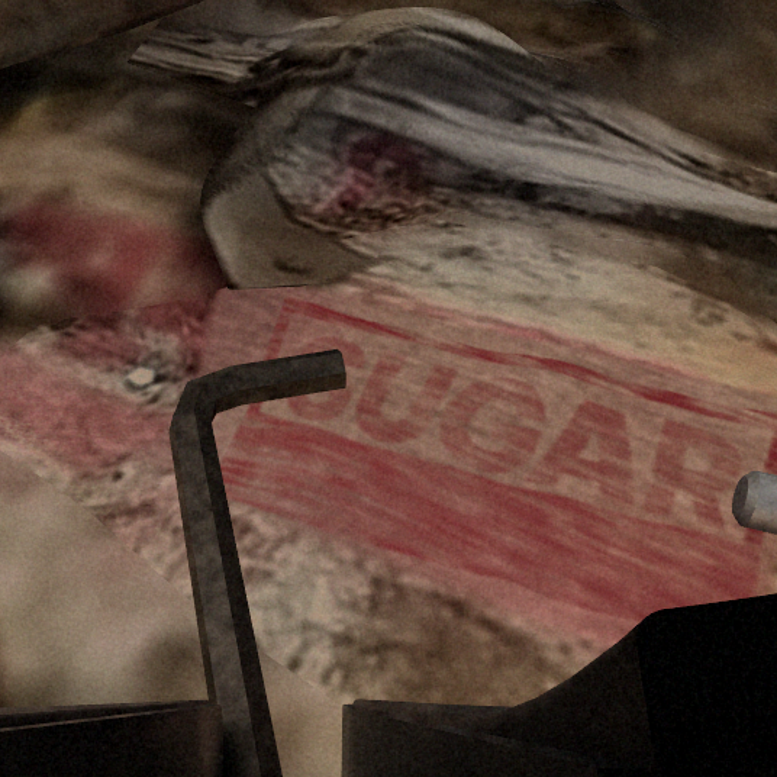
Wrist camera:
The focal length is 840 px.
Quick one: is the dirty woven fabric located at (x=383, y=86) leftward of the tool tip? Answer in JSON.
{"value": false}
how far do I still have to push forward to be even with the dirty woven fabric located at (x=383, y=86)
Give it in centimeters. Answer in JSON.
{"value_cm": 28.7}
